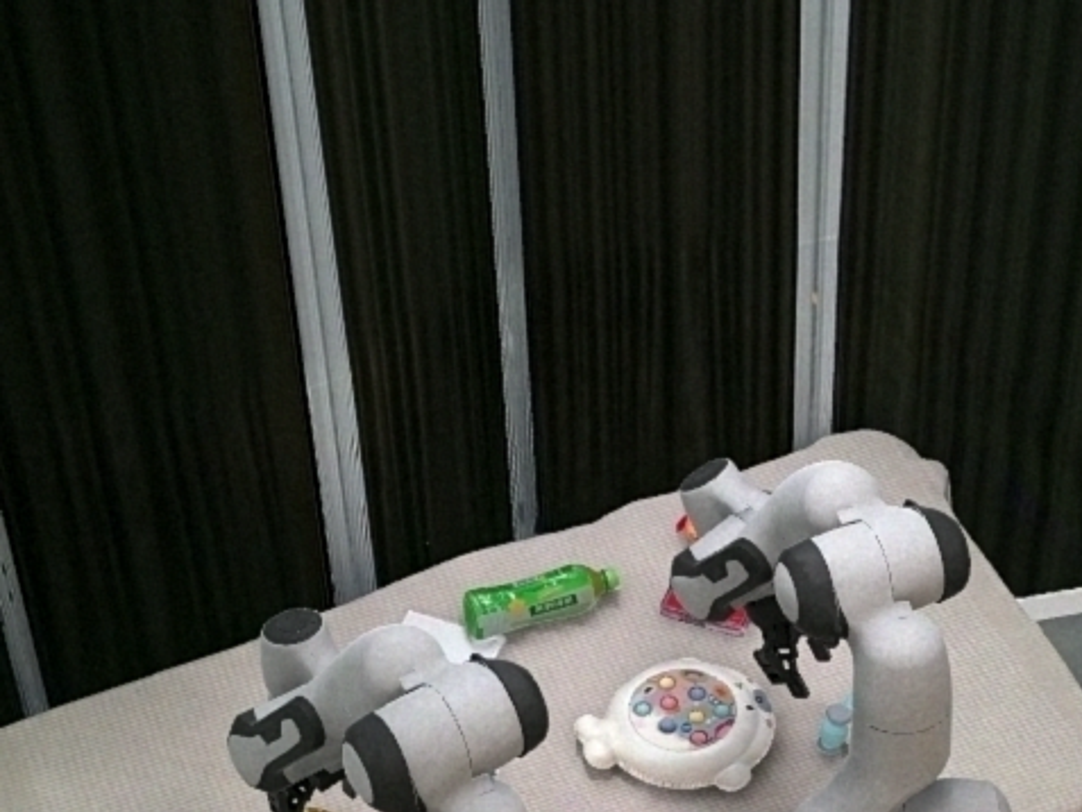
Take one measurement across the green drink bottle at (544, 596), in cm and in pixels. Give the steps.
Actual size ≈ 20.3 cm
Endpoints: (465, 617), (607, 581)
Apparent size = √((607 − 465)² + (617 − 581)²) = 146 px
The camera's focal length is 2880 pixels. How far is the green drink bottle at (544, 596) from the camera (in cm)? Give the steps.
Distance from the camera = focal length × actual size / apparent size = 2880 × 20.3 / 146 = 400.4 cm
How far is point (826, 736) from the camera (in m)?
3.78
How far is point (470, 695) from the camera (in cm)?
293.3
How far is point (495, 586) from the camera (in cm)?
394.7
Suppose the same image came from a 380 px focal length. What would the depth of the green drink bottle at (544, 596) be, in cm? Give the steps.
Distance from the camera = focal length × actual size / apparent size = 380 × 20.3 / 146 = 52.8 cm
